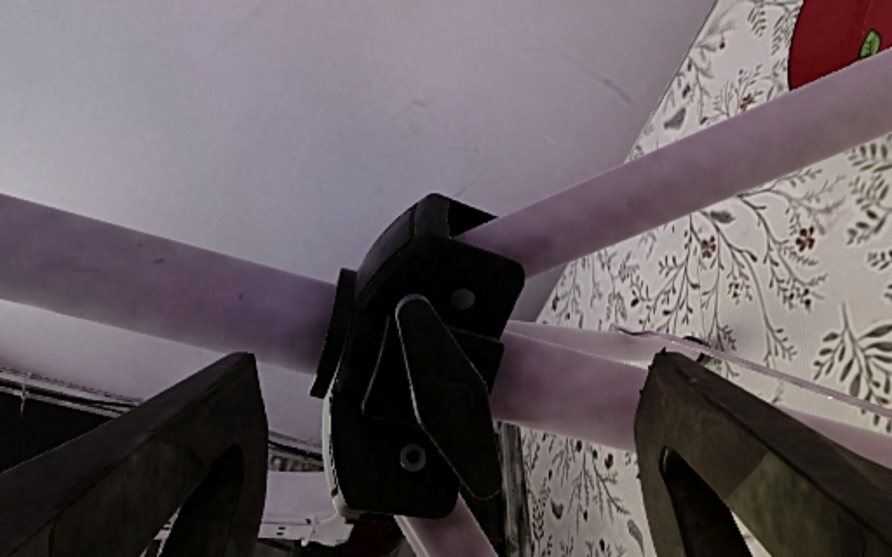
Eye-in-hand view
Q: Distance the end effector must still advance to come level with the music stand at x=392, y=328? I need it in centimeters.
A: ~1.4cm
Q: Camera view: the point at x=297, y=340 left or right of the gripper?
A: left
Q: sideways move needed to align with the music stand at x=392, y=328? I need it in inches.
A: 0.4in to the left
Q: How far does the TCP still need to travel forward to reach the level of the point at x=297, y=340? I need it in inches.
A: ~0.8in
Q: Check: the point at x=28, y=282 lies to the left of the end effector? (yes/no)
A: yes
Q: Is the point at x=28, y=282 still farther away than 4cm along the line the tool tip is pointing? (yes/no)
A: no
